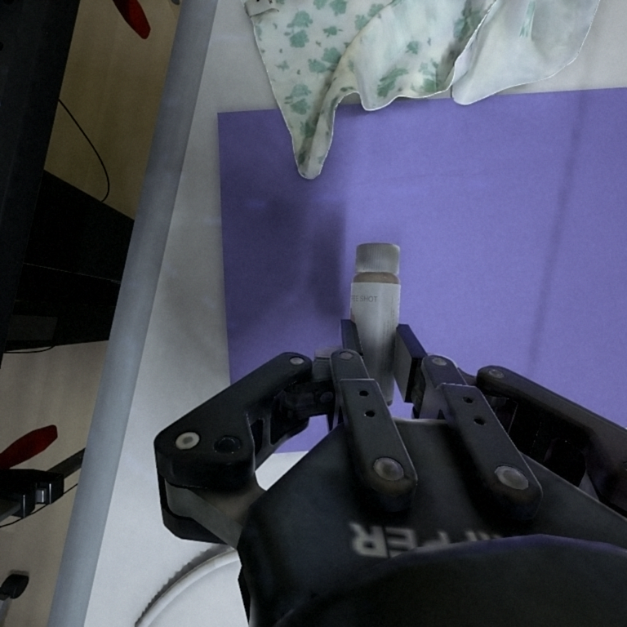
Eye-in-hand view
more remote of the spot at pixel column 78, row 311 and the spot at pixel column 502, row 33: The spot at pixel column 78, row 311
the spot at pixel column 66, row 373 camera depth: 969 millimeters
3D dist the spot at pixel column 615, row 340 to the spot at pixel column 155, row 367: 348 millimeters
Distance (the spot at pixel column 148, row 566, the spot at pixel column 66, row 373): 924 millimeters
the spot at pixel column 615, row 340 depth value: 256 millimeters
real distance the spot at pixel column 78, row 311 to the spot at pixel column 530, row 247: 833 millimeters
